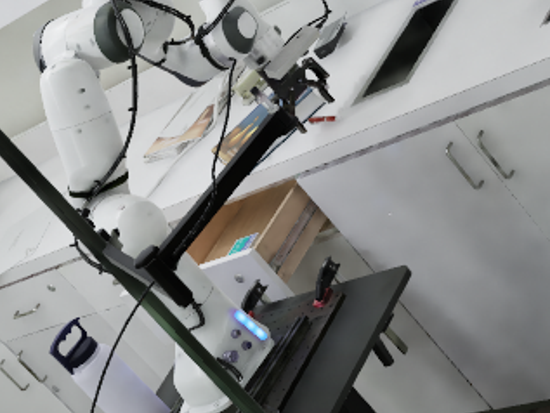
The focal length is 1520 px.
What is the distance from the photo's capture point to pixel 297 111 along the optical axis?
126.91 inches

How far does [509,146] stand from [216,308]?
0.628 metres

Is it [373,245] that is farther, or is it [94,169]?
[373,245]

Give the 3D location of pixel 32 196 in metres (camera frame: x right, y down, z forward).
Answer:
(-0.686, -0.027, 4.297)

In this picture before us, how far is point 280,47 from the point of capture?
3035 mm

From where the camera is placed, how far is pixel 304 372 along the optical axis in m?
2.631

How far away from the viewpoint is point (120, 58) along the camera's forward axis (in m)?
2.587

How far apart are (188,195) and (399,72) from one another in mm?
550

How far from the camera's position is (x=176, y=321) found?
2.299 meters

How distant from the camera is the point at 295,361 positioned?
8.721 feet

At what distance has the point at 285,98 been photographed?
10.091ft

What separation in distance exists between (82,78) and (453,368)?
3.994 feet

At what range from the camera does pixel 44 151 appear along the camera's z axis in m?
4.493

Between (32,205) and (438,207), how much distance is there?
1561 millimetres

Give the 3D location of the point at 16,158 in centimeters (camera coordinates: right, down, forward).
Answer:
(-36.9, -6.8, 217.3)

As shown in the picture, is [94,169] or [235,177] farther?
[94,169]

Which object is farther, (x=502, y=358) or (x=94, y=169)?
(x=502, y=358)

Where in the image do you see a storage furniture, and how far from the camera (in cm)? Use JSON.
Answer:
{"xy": [7, 313], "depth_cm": 405.1}
